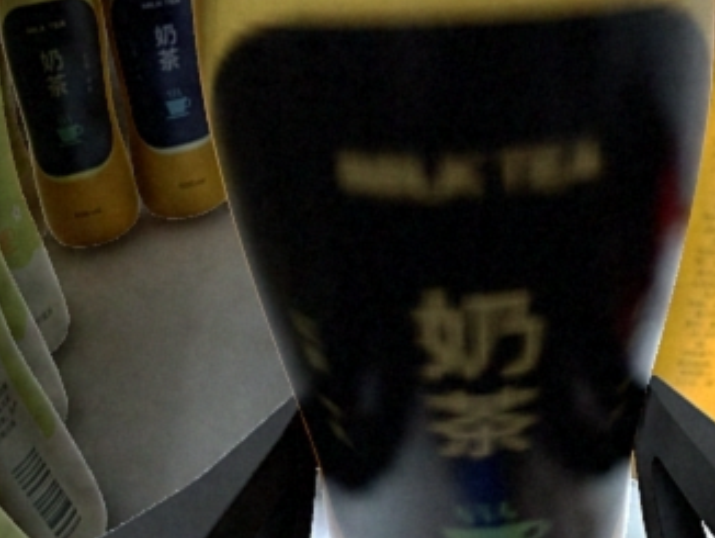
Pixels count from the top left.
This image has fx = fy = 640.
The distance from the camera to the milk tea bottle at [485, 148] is 54 millimetres.
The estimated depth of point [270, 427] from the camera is 102 millimetres.
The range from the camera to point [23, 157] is 386 millimetres.
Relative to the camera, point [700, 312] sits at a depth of 158 millimetres.
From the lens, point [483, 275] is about 62 millimetres away.
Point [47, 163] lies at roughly 367 millimetres from the camera.
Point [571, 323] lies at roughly 67 millimetres from the camera.
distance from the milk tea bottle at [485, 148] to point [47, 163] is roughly 377 millimetres
